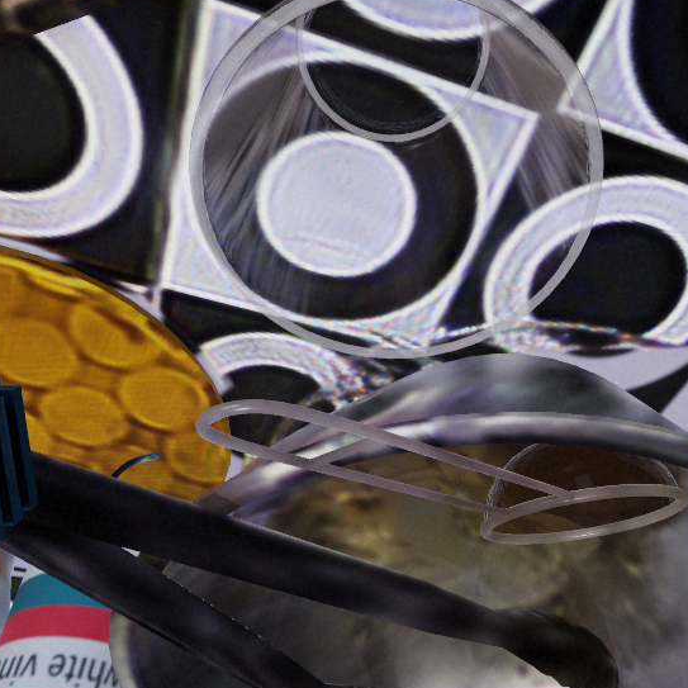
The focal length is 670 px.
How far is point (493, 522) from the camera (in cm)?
24.2
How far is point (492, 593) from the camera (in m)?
0.325
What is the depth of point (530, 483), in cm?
19.8
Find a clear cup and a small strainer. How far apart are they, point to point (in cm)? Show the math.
Clear cup: at (458, 193), depth ≈ 16.6 cm
Small strainer: at (569, 477), depth ≈ 22.8 cm
Gap across the image ≈ 9.1 cm
Depth gap = 22.8 − 16.6 = 6.2 cm
Total distance = √(gap across the image² + depth gap²) = √(9.1² + 6.2²) = 11.0 cm
